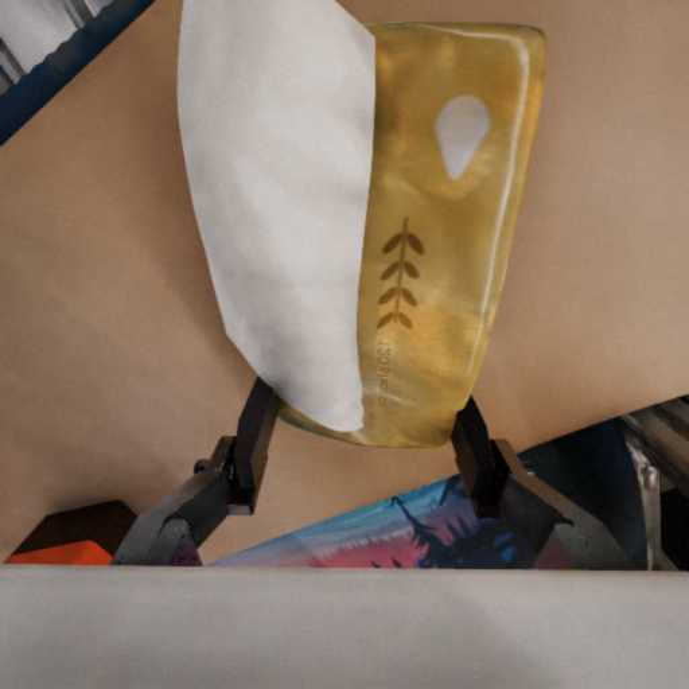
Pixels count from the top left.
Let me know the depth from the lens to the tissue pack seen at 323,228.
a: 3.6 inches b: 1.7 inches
a: 3.6 inches
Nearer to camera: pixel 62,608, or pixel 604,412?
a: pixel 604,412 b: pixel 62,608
b: pixel 62,608
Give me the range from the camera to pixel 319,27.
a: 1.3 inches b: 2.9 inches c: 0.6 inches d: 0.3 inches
b: 2.9 inches
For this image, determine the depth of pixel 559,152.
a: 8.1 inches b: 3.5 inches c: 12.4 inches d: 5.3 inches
d: 5.3 inches
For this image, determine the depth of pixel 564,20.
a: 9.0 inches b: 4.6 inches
b: 4.6 inches
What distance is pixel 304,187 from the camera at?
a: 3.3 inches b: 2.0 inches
a: 3.3 inches
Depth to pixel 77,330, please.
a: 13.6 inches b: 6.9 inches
b: 6.9 inches
